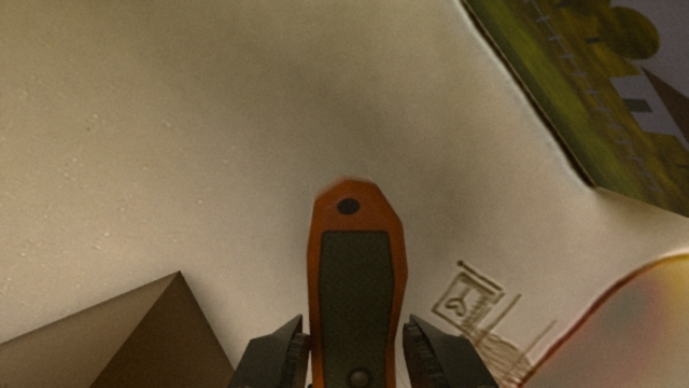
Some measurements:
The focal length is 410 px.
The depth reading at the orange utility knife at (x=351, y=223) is thirteen centimetres.
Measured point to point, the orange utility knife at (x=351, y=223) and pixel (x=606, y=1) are ten centimetres apart.
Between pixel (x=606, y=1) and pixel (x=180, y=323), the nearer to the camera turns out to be pixel (x=606, y=1).
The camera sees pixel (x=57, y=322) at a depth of twenty-two centimetres.
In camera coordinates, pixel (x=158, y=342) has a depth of eighteen centimetres.
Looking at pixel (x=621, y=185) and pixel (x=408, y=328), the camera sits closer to pixel (x=408, y=328).
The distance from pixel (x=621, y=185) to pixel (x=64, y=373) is twenty-six centimetres.
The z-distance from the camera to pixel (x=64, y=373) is fifteen centimetres.
